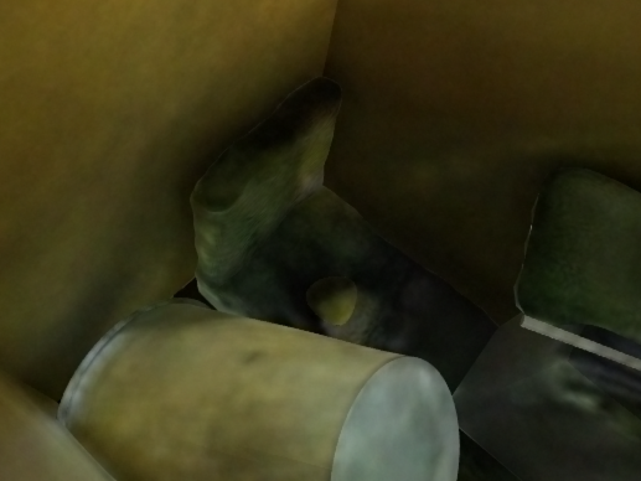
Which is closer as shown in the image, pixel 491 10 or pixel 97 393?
pixel 491 10

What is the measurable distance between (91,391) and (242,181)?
92 mm

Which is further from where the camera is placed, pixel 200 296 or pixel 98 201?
pixel 200 296

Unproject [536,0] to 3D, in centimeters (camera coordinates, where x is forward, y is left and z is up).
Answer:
(15.6, -5.8, 6.5)

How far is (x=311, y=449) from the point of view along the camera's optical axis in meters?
0.142

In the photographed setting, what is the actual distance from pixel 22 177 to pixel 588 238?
5.94 inches

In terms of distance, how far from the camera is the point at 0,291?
170 millimetres

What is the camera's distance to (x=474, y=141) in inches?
8.28

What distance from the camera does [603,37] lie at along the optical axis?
153 mm

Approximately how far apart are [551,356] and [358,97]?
0.398 ft

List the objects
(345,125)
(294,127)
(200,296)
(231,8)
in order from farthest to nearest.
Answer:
(200,296) → (345,125) → (294,127) → (231,8)

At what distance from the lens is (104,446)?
0.193m

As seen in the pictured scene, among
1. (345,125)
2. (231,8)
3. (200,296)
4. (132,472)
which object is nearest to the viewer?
(231,8)

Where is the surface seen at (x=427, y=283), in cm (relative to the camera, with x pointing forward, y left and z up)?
(27.2, -4.9, -2.0)

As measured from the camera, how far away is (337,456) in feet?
0.459

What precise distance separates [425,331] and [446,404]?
3.32 inches

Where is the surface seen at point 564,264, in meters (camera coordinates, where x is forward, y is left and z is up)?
(0.159, -0.066, -0.006)

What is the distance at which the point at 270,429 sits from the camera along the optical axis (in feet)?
0.499

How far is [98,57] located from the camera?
13.5 centimetres

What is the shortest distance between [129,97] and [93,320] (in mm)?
117

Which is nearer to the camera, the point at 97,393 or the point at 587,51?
the point at 587,51

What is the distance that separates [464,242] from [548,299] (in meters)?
0.106

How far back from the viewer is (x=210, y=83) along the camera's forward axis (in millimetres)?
178
